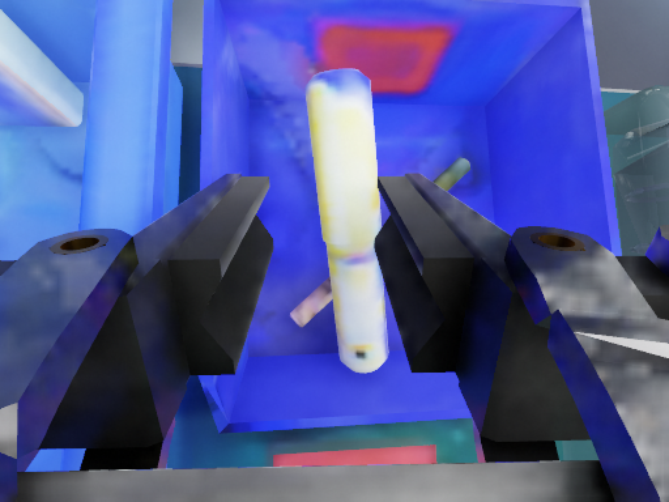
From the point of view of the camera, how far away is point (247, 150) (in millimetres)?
158

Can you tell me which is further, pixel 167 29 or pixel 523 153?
pixel 523 153

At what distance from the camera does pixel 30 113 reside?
0.465ft

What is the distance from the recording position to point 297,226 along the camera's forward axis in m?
0.159

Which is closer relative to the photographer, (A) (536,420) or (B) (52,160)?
(A) (536,420)

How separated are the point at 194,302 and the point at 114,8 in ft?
0.267

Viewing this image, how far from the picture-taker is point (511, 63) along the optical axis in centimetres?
14.7

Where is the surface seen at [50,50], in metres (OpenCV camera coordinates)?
(-0.103, -0.073, 0.137)

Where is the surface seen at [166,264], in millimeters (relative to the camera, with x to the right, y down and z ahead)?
(-24, 2, 54)

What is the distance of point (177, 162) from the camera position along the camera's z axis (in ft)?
0.504

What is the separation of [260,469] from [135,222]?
0.076 metres

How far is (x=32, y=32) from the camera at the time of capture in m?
0.128

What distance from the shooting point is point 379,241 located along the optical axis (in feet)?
0.348

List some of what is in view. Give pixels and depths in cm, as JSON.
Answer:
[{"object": "white cylinder", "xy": [358, 305], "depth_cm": 13.0}]

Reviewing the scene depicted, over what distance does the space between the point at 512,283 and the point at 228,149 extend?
0.101m

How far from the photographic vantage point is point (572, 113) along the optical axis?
0.408ft

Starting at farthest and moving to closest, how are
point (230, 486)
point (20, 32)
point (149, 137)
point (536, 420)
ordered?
point (20, 32)
point (149, 137)
point (536, 420)
point (230, 486)

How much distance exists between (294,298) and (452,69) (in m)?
0.111
